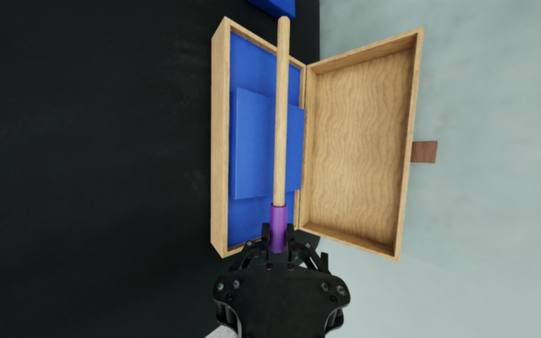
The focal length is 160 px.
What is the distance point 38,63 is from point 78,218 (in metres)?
0.123

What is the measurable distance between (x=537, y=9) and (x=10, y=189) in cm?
48.2

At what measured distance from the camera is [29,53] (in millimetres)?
114

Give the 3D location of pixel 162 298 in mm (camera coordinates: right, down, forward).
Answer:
(-124, 149, 180)

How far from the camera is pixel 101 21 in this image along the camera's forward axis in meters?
0.134

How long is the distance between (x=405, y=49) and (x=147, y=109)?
0.300 metres

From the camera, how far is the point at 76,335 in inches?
5.53

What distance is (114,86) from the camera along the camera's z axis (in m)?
0.142

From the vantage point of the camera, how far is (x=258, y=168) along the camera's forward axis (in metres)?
0.184

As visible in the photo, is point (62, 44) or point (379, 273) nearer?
point (62, 44)

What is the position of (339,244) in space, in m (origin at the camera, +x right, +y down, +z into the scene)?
(0.160, 0.175, 0.364)

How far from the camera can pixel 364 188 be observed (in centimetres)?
22.3

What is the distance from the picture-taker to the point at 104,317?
151 mm

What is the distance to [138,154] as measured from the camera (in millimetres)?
156

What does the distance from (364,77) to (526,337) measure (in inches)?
14.55

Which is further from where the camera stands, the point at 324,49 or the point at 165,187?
the point at 324,49

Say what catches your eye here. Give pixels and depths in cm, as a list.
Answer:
- rod [280,145]: 15.4 cm
- case [359,194]: 22.7 cm

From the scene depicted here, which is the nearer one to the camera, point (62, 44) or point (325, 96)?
point (62, 44)
